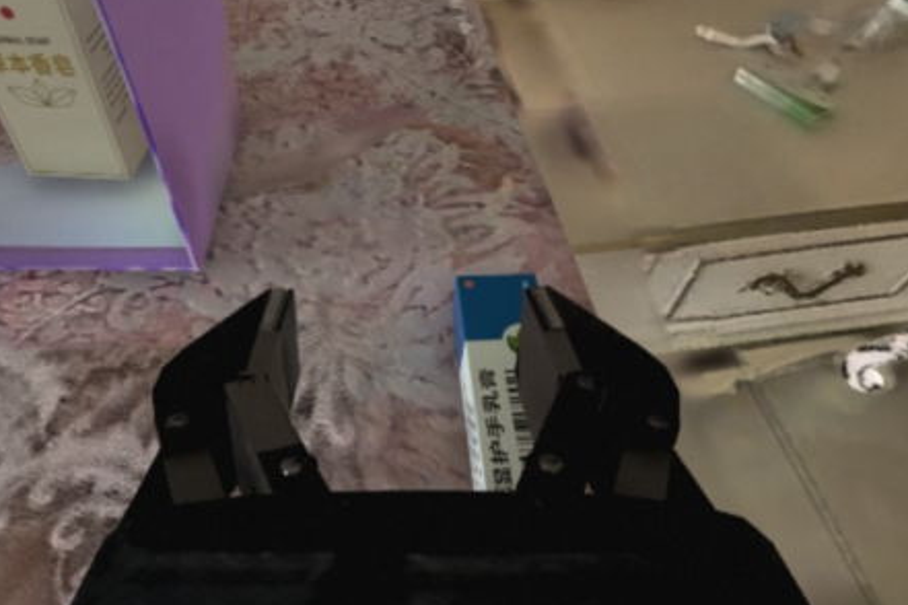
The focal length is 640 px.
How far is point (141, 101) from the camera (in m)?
0.223
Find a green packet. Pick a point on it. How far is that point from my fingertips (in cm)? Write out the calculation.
Where the fingertips would meet: at (406, 327), depth ~ 17.2 cm
Green packet: at (771, 87), depth ~ 75.8 cm
Forward = object depth - fingertip depth = 75.8 - 17.2 = 58.6 cm
Right of the fingertips ~ 44.8 cm
Down from the fingertips ~ -23.6 cm
Distance = sqrt(forward**2 + right**2 + down**2) = sqrt(58.6**2 + 44.8**2 + (-23.6)**2) = 77.4 cm
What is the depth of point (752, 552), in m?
0.074
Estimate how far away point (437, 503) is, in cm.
8.2
